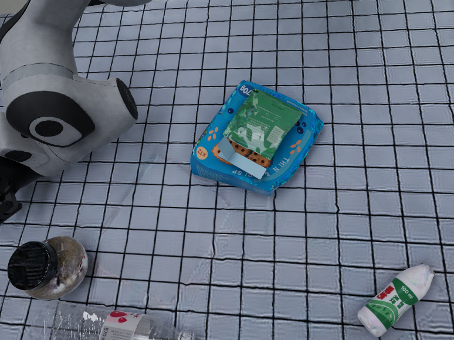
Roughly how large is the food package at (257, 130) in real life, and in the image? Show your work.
Physical span: about 9.8 cm
Opposite edges: (246, 148), (278, 99)
Span in the image = sqrt((278 - 246)^2 + (148 - 99)^2) = 59 px
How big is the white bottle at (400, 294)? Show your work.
Physical span: about 11.9 cm
Opposite edges: (365, 327), (430, 267)
Span in the image = sqrt((430 - 365)^2 + (327 - 267)^2) = 88 px
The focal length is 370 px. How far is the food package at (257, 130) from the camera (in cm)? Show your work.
Depth = focal length * physical span / span in the image = 370 * 9.8 / 59 = 61.5 cm
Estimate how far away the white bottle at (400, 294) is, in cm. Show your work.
Depth = focal length * physical span / span in the image = 370 * 11.9 / 88 = 50.0 cm
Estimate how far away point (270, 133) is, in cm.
56.1
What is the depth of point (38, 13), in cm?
46.8
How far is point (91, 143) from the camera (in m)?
0.536
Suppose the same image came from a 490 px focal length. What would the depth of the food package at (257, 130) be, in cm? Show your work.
Depth = focal length * physical span / span in the image = 490 * 9.8 / 59 = 81.4 cm
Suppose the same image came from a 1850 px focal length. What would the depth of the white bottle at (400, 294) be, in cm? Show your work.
Depth = focal length * physical span / span in the image = 1850 * 11.9 / 88 = 250.2 cm
